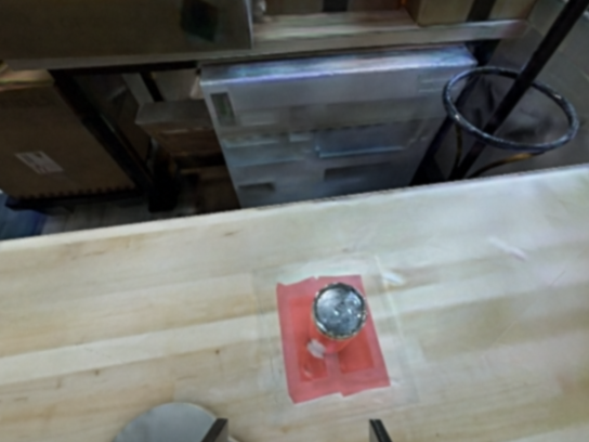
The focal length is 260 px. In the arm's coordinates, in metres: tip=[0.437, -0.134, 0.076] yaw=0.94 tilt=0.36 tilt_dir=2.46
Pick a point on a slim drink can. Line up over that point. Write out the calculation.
Slim drink can: pixel (328, 328)
Spot straight below the gripper: (301, 405)
Error right in the picture ≈ 0.026 m
Error up in the picture ≈ 0.068 m
Picture right, in the arm's axes = (cos(yaw), sin(yaw)) = (cos(0.94), sin(0.94)) = (0.590, 0.808)
Picture up, in the arm's axes = (-sin(yaw), cos(yaw)) = (-0.808, 0.590)
Move = error right × picture right + error up × picture up = 0.026 × (0.590, 0.808) + 0.068 × (-0.808, 0.590) = (-0.040, 0.061) m
New position = tip + move = (0.437, -0.134) + (-0.040, 0.061) = (0.397, -0.073) m
Length of the move = √((-0.040)² + 0.061²) = 0.073 m
Lined up already (within 0.02 m)? 0.073 ≥ 0.02, so no
